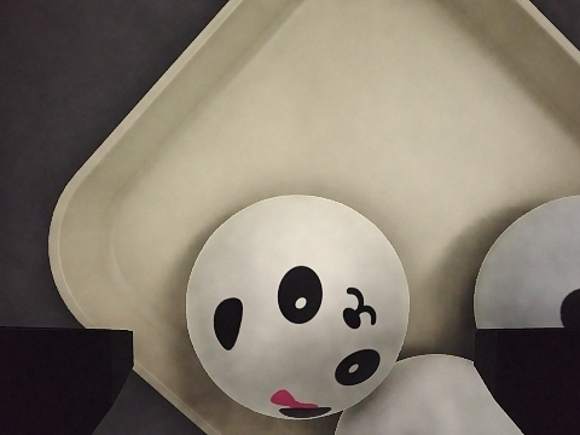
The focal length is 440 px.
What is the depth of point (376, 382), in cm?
12.4
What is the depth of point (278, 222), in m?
0.12
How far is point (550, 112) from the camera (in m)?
0.15
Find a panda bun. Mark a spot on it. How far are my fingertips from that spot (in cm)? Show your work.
Where the fingertips would meet: at (303, 338), depth ≈ 10.9 cm
Panda bun: at (329, 338), depth ≈ 11.0 cm
Ahead = object depth − fingertip depth = 11.0 − 10.9 = 0.1 cm
Right of the fingertips ≈ 0.7 cm
Down from the fingertips ≈ 0.0 cm
Total distance = √(ahead² + right² + down²) = √(0.1² + 0.7² + 0.0²) = 0.7 cm
